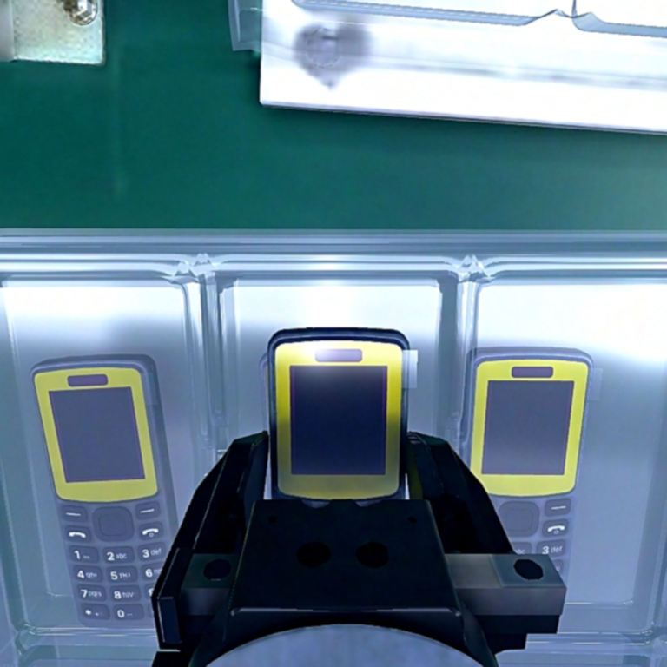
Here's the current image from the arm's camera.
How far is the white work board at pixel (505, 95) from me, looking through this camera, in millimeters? 167
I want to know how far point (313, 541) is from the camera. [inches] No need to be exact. 3
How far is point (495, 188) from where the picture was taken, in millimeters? 186
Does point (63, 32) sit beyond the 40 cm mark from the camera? No
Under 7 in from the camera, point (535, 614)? Yes
